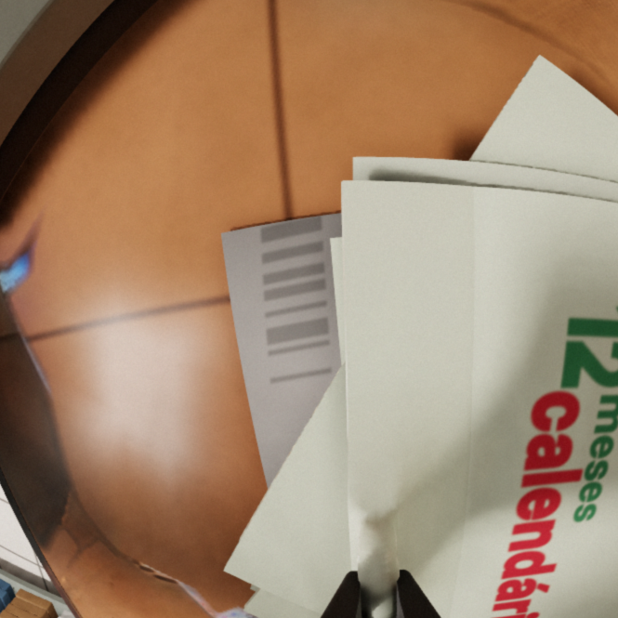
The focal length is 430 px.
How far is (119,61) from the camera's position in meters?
0.152

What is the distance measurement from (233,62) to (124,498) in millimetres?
202

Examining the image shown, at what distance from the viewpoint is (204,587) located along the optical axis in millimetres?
193

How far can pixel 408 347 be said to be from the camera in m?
0.100

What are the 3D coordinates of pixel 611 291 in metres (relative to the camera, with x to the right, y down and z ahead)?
(0.079, -0.008, 0.094)

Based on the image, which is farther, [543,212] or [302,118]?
[302,118]

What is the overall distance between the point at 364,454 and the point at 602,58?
175 mm

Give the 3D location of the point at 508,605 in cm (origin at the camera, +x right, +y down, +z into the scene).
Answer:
(7.1, 10.6, 11.5)

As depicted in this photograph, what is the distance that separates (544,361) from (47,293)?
0.651 feet

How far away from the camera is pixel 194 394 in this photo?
0.172 m

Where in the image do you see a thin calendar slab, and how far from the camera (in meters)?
(468, 471), 0.104 meters

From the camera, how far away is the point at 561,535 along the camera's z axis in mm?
107

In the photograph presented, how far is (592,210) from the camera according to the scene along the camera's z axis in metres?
0.092

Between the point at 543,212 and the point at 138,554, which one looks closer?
the point at 543,212

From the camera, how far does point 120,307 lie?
17.0 centimetres

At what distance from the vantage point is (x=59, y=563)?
21.0cm

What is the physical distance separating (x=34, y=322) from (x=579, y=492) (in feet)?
0.769

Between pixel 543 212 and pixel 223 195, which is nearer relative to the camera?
pixel 543 212
